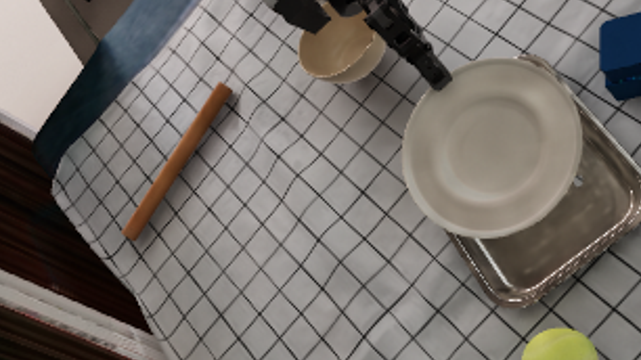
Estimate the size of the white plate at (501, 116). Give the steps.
Real size ≈ 18.2 cm
Edge pixels: (425, 214), (559, 80)
Size in pixels = √((559 - 425)² + (214 - 80)²) = 190 px
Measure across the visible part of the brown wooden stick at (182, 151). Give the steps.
Real size ≈ 24.9 cm
Edge pixels: (127, 237), (226, 85)
Size in pixels = √((226 - 127)² + (237 - 85)²) = 181 px
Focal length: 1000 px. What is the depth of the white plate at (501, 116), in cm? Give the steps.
Distance = focal length × real size / size in pixels = 1000 × 18.2 / 190 = 95.8 cm
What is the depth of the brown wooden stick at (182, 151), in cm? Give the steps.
Distance = focal length × real size / size in pixels = 1000 × 24.9 / 181 = 137.6 cm
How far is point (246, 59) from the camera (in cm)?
139.5
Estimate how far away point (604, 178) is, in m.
0.977
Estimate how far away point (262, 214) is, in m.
1.264
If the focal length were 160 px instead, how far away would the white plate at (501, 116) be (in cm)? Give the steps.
Distance = focal length × real size / size in pixels = 160 × 18.2 / 190 = 15.3 cm
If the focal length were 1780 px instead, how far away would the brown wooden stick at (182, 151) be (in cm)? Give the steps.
Distance = focal length × real size / size in pixels = 1780 × 24.9 / 181 = 244.9 cm
